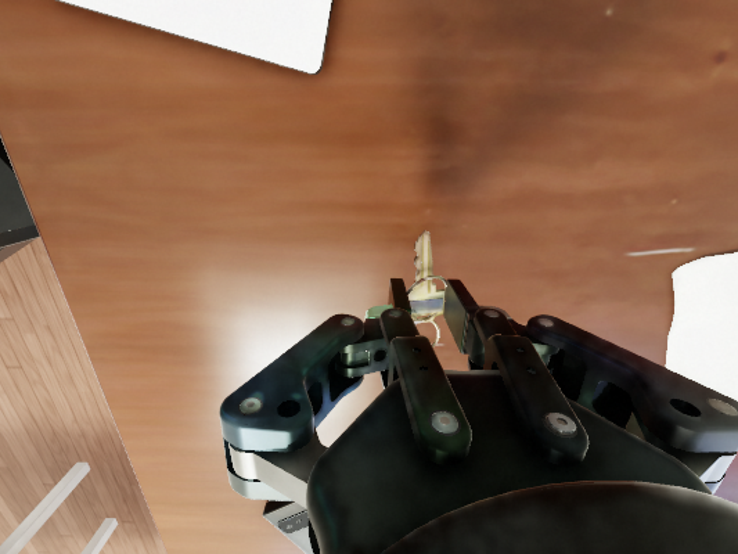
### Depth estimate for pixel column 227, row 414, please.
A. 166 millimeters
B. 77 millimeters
B.

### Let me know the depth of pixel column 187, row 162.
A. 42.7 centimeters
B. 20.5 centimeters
B.

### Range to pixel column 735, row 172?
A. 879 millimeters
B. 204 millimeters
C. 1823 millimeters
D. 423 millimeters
B.

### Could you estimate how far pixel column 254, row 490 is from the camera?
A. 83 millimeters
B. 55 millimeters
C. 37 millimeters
A.

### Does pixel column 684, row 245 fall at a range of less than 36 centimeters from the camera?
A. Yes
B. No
A.

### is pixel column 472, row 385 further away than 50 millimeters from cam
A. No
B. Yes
B.

